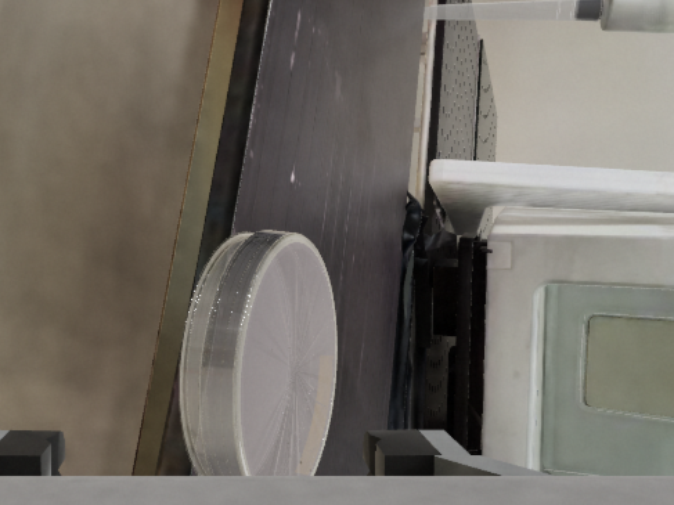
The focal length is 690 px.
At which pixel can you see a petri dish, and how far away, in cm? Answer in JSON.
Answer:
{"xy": [287, 339], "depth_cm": 22.7}

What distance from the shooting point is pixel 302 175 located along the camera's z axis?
0.295 metres

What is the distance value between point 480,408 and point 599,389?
0.898 ft

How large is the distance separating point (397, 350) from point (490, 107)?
0.618 meters

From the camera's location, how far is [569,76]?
4.134 ft

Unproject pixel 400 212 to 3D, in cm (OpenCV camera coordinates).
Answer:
(4.0, -2.7, 47.5)

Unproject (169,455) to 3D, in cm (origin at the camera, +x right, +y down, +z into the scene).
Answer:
(-5.3, 6.4, 21.1)

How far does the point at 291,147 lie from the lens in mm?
283

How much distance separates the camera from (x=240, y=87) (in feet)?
0.822

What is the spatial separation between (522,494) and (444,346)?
59.7 cm

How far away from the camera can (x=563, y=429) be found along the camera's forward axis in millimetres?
784

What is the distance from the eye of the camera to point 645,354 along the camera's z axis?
0.749 metres

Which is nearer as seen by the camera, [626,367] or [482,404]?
[482,404]

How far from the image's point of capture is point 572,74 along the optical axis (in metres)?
1.260

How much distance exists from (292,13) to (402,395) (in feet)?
0.893

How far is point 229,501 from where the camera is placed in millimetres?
71
